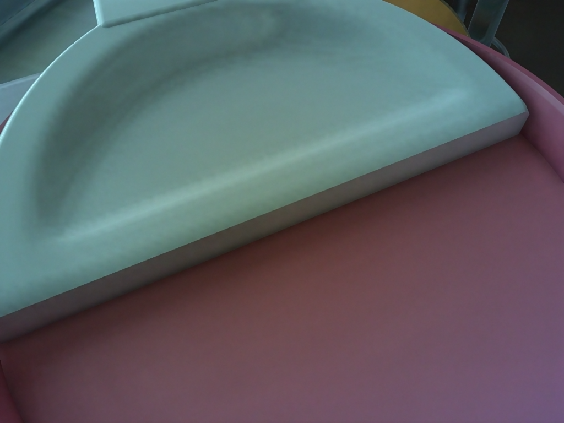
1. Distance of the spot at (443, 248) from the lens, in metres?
The spot at (443, 248) has a depth from the camera of 0.064 metres.
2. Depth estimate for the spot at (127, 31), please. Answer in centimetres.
Relative to the camera, the spot at (127, 31) sits at a depth of 6.9 centimetres.
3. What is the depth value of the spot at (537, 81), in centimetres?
Measured from the camera, the spot at (537, 81) is 7.3 centimetres away.
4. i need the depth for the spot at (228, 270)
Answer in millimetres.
The distance between the lens and the spot at (228, 270) is 62 millimetres.
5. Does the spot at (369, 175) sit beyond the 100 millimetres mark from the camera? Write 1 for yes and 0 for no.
0
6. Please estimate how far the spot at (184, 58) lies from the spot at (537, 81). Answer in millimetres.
Measured point to point, the spot at (184, 58) and the spot at (537, 81) are 50 millimetres apart.
